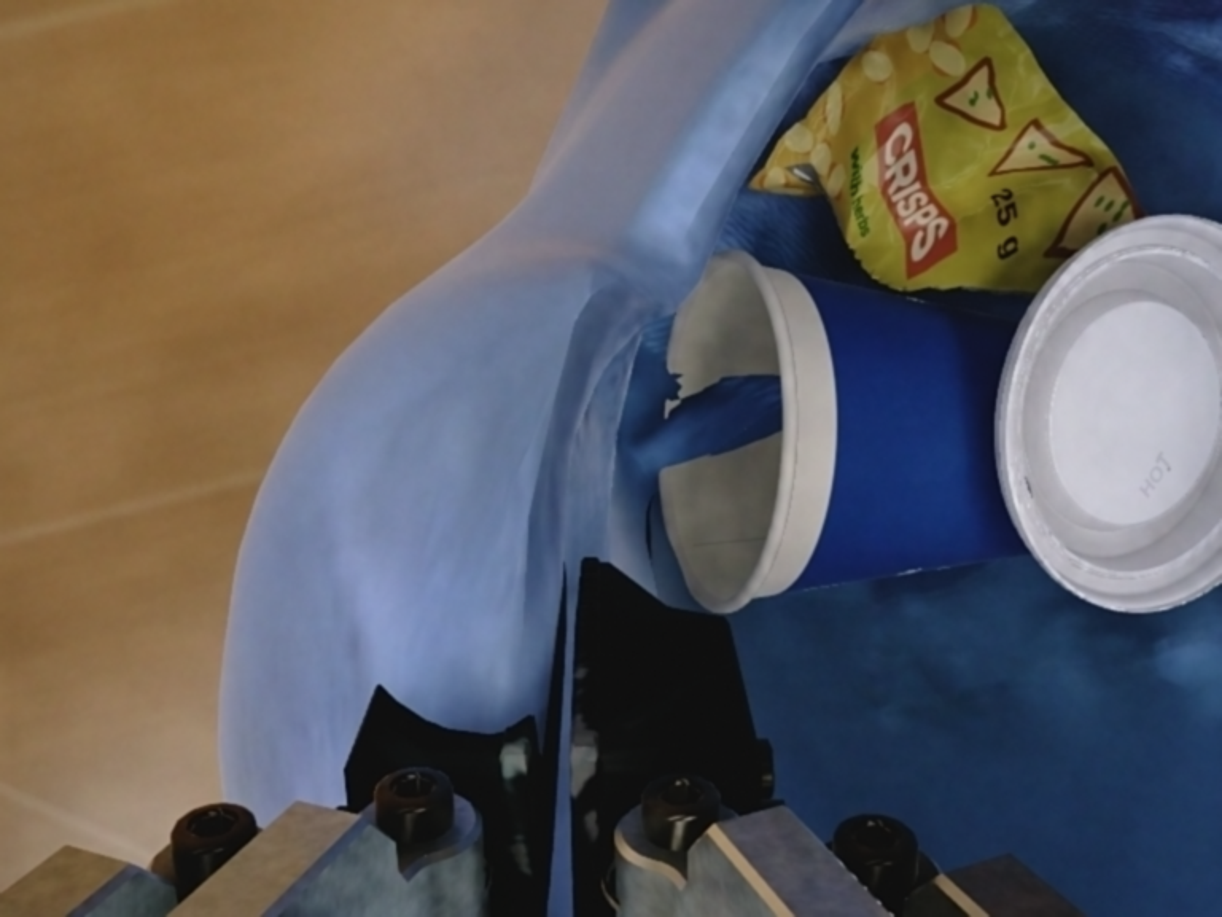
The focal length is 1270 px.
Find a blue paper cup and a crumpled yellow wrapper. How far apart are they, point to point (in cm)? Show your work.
Blue paper cup: pixel (887, 438), depth ≈ 28.0 cm
Crumpled yellow wrapper: pixel (939, 134), depth ≈ 30.6 cm
Offset in the image plane ≈ 7.6 cm
Depth offset = 30.6 - 28.0 = 2.6 cm
Distance = √(offset in the image plane² + depth offset²) = √(7.6² + 2.6²) = 8.0 cm
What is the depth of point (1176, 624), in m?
0.314
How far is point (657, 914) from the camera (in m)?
0.084
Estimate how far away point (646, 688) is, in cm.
10.4
